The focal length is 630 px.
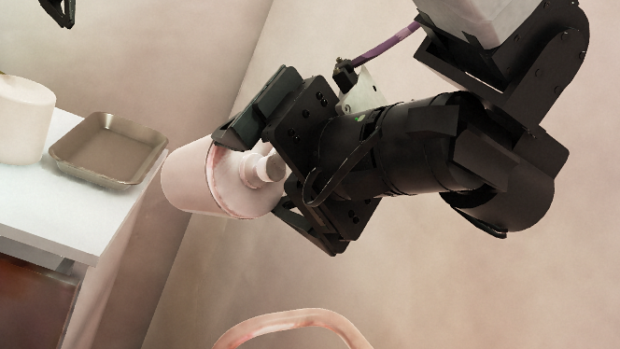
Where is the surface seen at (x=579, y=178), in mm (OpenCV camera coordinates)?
(240, 4, 555)

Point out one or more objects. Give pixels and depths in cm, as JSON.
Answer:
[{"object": "white jar", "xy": [26, 118], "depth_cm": 73.6}, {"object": "metal tray", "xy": [122, 146], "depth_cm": 92.8}, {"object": "pink trolley cart", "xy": [293, 319], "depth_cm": 67.7}]

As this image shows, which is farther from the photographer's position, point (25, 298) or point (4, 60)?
point (4, 60)

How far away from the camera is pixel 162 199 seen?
1.260 meters

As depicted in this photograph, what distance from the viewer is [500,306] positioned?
0.602 meters

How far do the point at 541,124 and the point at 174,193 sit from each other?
0.349 meters

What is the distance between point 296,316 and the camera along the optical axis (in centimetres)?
67.9

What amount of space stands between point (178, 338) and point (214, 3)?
64.2 cm

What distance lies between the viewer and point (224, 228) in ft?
3.804

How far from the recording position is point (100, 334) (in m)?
1.353

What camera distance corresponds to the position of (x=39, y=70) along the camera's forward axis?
3.481 ft

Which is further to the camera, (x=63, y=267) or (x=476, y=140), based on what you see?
(x=63, y=267)

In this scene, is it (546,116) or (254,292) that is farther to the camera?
(254,292)

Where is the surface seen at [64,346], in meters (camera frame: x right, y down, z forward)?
(-0.288, 0.203, 0.748)

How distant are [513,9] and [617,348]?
0.327 metres

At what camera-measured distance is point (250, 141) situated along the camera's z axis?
41.5 centimetres

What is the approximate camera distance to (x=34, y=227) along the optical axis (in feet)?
2.154

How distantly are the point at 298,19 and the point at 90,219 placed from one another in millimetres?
522
